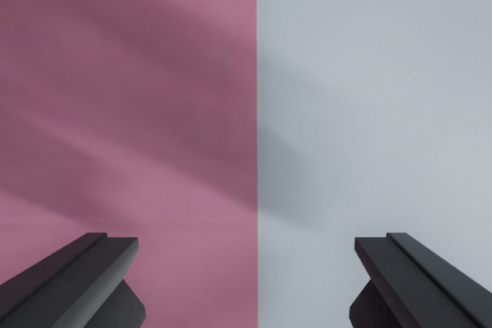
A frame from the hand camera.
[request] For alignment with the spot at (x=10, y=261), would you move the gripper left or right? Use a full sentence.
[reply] In the photo, the spot at (x=10, y=261) is found to the left of the gripper.
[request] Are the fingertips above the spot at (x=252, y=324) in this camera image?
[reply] Yes.
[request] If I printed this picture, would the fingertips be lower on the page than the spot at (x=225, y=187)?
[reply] Yes.
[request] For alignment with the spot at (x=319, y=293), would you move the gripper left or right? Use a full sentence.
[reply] In the photo, the spot at (x=319, y=293) is found to the right of the gripper.
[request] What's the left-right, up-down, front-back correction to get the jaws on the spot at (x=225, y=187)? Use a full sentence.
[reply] The gripper-frame move from the fingertips to the spot at (x=225, y=187) is 0.8 centimetres to the left, 1.5 centimetres up and 3.0 centimetres forward.
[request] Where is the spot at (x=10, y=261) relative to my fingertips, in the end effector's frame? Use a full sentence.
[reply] The hand-frame displacement from the fingertips to the spot at (x=10, y=261) is 8.6 centimetres to the left, 1.3 centimetres down and 3.4 centimetres forward.
